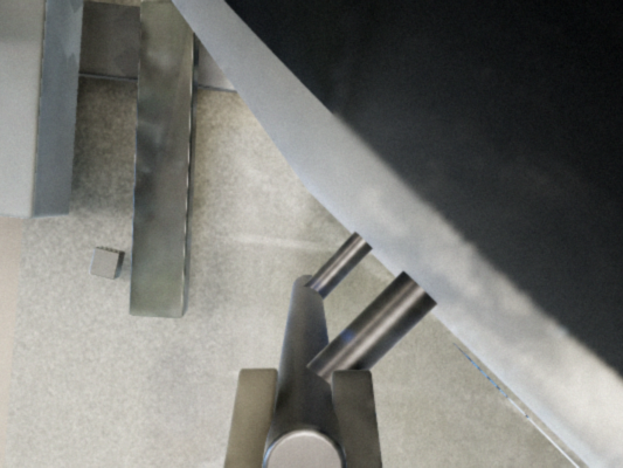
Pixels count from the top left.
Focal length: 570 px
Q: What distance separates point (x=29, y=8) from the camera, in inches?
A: 21.4
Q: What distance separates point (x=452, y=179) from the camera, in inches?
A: 4.6
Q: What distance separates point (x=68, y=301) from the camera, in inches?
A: 26.4
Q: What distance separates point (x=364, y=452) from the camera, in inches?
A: 3.4
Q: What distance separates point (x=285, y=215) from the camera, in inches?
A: 26.2
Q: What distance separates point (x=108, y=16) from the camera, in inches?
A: 24.8
